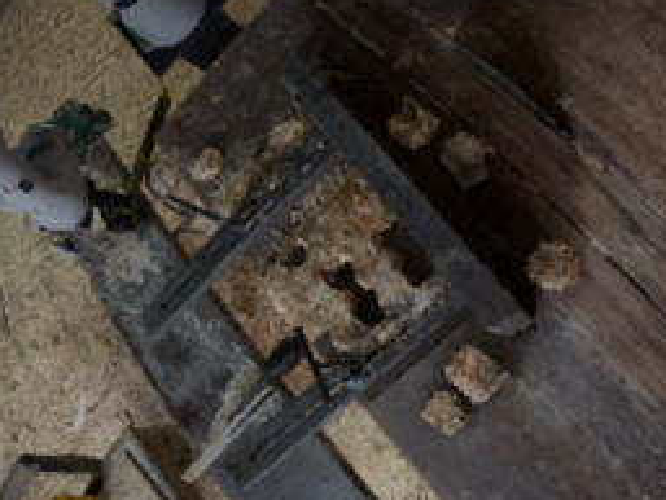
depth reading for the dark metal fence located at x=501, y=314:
0.818 metres
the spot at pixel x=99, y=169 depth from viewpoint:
1.490 metres
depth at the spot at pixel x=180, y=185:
1.292 metres
